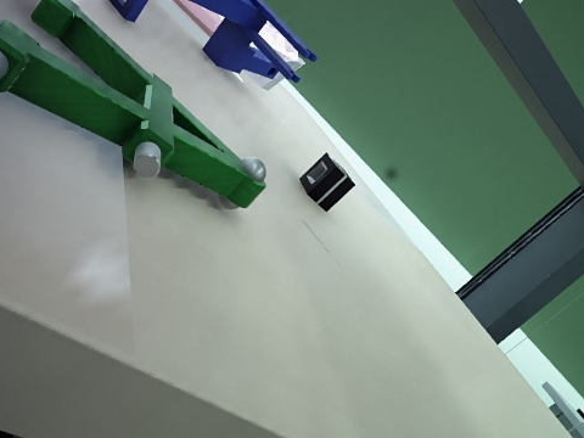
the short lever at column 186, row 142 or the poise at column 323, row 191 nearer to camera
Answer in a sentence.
Comparing the short lever at column 186, row 142 and the poise at column 323, row 191, the smaller distance from the camera belongs to the short lever.
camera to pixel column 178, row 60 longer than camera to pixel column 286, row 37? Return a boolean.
False
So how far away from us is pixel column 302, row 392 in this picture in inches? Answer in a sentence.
The image puts pixel column 302, row 392 at a depth of 4.0 inches.
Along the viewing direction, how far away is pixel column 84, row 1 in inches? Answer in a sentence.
The distance from the camera to pixel column 84, row 1 is 8.0 inches.
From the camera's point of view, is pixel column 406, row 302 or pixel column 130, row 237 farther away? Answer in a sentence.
Comparing pixel column 406, row 302 and pixel column 130, row 237, the more distant object is pixel column 406, row 302.
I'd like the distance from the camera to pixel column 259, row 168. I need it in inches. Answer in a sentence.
Relative to the camera, pixel column 259, row 168 sits at a depth of 5.6 inches.
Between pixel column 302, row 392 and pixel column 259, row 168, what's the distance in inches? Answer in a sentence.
The 3D distance between pixel column 302, row 392 and pixel column 259, row 168 comes to 2.4 inches.
